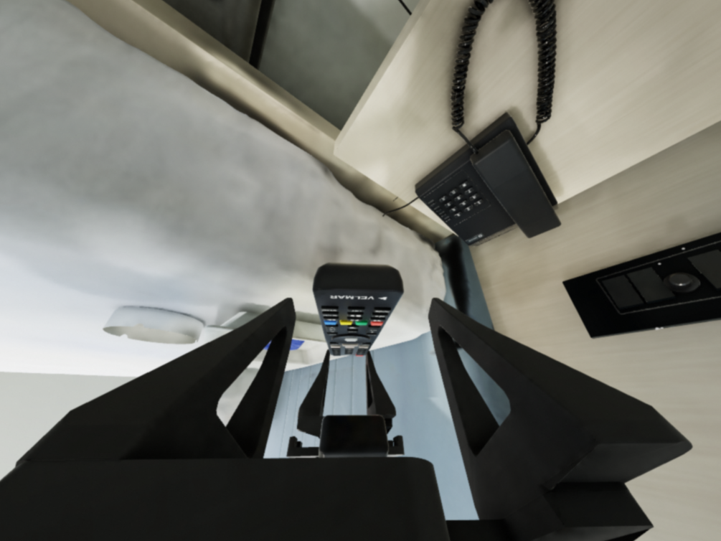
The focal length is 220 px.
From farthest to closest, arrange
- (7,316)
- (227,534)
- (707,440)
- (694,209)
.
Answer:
(7,316)
(694,209)
(707,440)
(227,534)

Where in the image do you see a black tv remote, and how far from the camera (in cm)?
(349, 313), 12.9 cm

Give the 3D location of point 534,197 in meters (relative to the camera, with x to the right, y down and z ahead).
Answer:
(0.240, -0.099, 0.290)

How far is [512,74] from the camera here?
0.755ft

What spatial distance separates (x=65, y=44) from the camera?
21.1 cm

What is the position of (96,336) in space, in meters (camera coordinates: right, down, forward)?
(-0.562, 0.140, 0.469)

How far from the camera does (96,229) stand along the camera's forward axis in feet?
0.621

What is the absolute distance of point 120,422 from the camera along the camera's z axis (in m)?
0.040

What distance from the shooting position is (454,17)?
0.644 feet

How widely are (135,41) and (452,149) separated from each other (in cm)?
39.8

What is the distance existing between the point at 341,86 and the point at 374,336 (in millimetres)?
630

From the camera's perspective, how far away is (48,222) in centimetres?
17.8

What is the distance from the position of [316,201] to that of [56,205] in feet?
0.798

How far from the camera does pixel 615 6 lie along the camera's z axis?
7.42 inches

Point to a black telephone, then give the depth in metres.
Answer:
(524, 209), 0.308 metres

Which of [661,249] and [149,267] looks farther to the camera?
[661,249]

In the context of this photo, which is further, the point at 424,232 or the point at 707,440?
the point at 424,232

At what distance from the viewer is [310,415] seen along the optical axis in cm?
19.7

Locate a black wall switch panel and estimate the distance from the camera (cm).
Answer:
[657,317], 25.5 cm

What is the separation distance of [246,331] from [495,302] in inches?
18.25

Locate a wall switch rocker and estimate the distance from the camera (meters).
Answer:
(709,267), 0.235 meters

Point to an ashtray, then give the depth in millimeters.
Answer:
(187, 328), 341 millimeters
